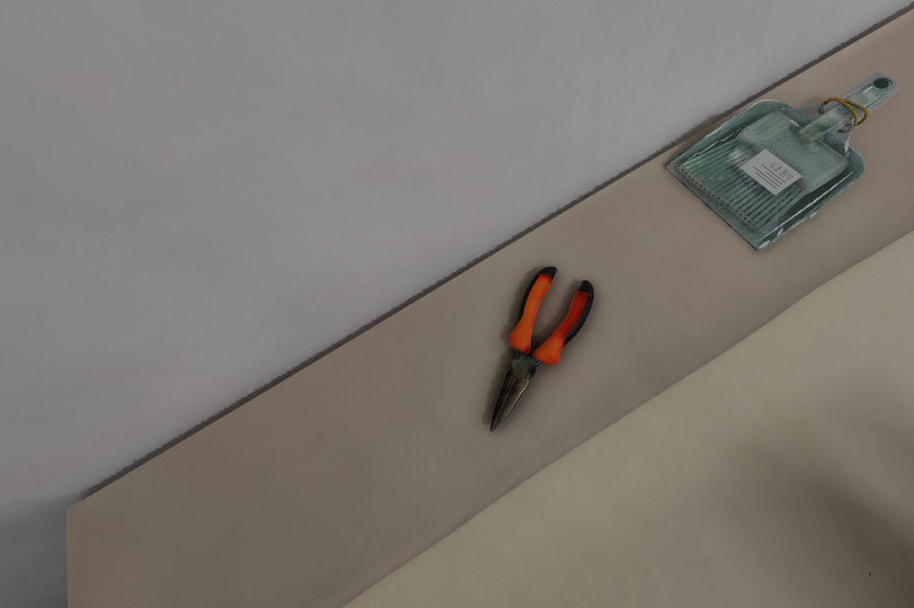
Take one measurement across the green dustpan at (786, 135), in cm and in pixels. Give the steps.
Real span ≈ 12.3 cm
Opposite edges: (763, 100), (830, 200)
Apparent span = √((830 - 763)² + (200 - 100)²) = 120 px
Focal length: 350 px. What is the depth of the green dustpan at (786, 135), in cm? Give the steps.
Distance from the camera = focal length × real span / apparent span = 350 × 12.3 / 120 = 35.9 cm
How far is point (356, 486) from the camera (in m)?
0.304
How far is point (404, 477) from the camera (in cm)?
30.2
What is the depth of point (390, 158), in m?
0.220
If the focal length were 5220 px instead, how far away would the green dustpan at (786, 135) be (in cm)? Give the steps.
Distance from the camera = focal length × real span / apparent span = 5220 × 12.3 / 120 = 535.1 cm
